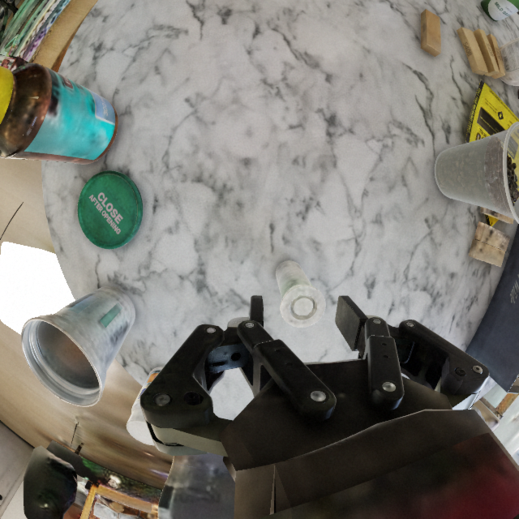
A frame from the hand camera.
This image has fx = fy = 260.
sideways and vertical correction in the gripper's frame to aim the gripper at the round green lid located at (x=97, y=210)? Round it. 21 centimeters to the left, 7 centimeters up.
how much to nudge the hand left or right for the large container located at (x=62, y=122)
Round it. 18 centimeters to the left.
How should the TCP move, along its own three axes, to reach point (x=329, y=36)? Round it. 5 centimeters to the right, 26 centimeters up, 10 centimeters forward.
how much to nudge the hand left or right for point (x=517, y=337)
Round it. 34 centimeters to the right.
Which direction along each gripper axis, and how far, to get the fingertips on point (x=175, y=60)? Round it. 12 centimeters to the left, 23 centimeters up, 10 centimeters forward.
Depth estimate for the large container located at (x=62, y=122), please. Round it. 14 centimeters.
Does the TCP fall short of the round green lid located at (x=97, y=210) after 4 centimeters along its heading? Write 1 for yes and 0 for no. 1
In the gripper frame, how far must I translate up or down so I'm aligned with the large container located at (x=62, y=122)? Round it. 14 centimeters up.
